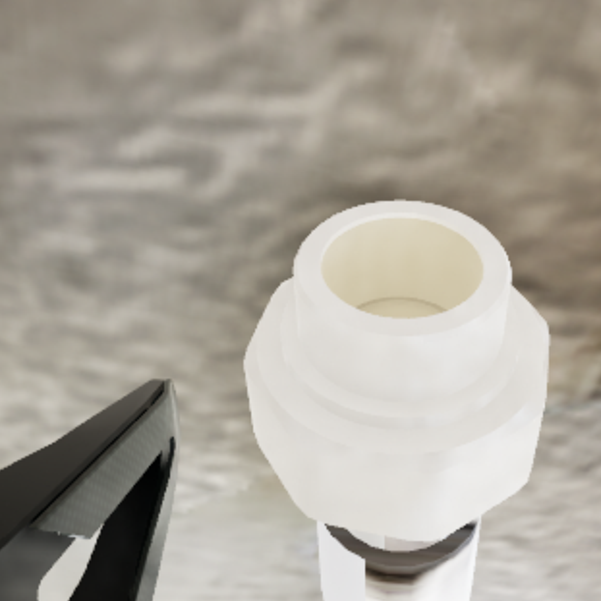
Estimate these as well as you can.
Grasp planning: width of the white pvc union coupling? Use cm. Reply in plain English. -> The true width of the white pvc union coupling is 5.9 cm.
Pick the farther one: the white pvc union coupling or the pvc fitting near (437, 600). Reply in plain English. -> In this photo, of the white pvc union coupling and the pvc fitting near (437, 600), the more distant one is the pvc fitting.
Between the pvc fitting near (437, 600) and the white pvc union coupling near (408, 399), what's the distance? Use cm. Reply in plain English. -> From the pvc fitting near (437, 600) to the white pvc union coupling near (408, 399) it is 8.8 cm.
